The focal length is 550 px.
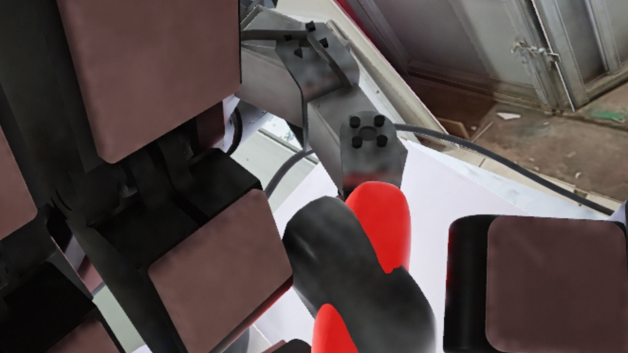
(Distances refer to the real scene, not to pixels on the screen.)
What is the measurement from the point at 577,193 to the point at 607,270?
1.504 meters

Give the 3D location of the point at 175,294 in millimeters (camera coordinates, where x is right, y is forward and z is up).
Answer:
(-21, 82, -18)

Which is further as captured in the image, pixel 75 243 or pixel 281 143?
pixel 281 143

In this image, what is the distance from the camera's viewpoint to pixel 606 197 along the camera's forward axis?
1.399 meters

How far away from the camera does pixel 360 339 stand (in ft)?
0.336

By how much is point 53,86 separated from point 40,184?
0.042ft

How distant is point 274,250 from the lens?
0.315 ft

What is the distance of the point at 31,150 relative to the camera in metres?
0.079

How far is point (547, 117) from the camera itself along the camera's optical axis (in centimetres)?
161.0

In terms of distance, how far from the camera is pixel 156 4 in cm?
6.2

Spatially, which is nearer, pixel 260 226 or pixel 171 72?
pixel 171 72

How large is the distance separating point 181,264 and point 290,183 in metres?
0.412

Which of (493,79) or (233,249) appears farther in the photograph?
(493,79)

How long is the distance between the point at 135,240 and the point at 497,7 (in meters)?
1.446

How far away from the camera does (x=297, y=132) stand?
0.231 m

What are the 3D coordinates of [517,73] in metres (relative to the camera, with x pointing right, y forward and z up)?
(0.580, 1.587, 0.293)

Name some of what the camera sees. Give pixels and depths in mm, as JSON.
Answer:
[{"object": "red utility knife", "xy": [391, 209], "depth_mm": 107}]

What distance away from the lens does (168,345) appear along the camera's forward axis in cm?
8.9
